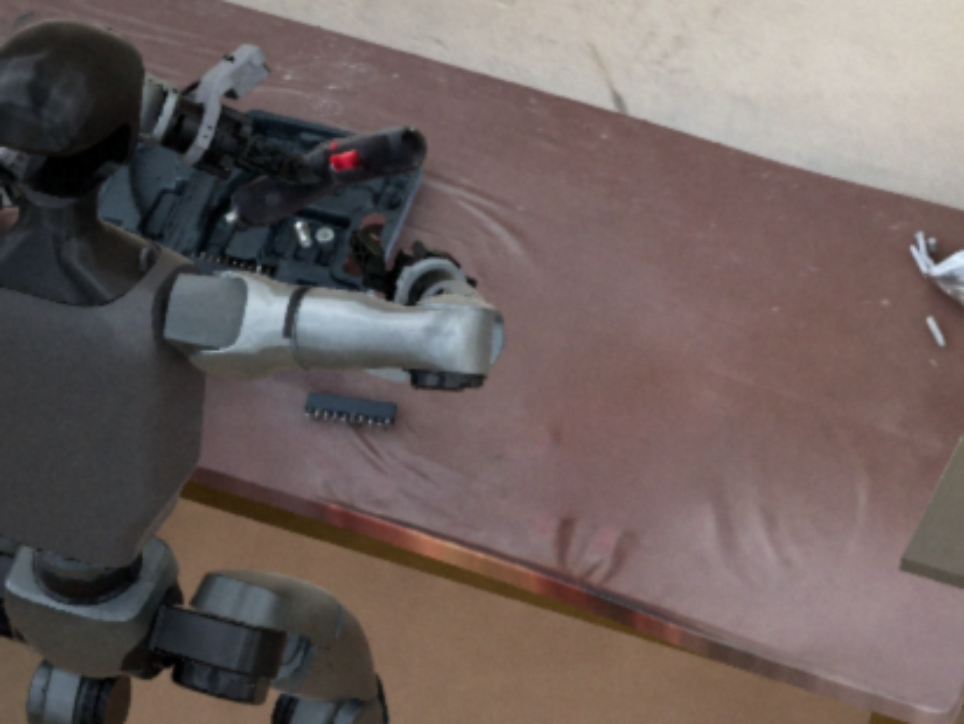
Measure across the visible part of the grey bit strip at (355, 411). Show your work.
Actual size: about 8.0 cm
Endpoints: (306, 406), (394, 415)
Size in pixels = sqrt((394 - 306)^2 + (415 - 406)^2) = 88 px
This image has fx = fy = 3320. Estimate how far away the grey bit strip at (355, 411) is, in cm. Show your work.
Depth = focal length * actual size / size in pixels = 3320 * 8.0 / 88 = 301.8 cm
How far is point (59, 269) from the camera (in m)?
2.612
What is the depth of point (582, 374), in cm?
301.7
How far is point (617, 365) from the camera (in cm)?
302.4
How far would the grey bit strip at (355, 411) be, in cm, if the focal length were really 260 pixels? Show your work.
Depth = focal length * actual size / size in pixels = 260 * 8.0 / 88 = 23.6 cm
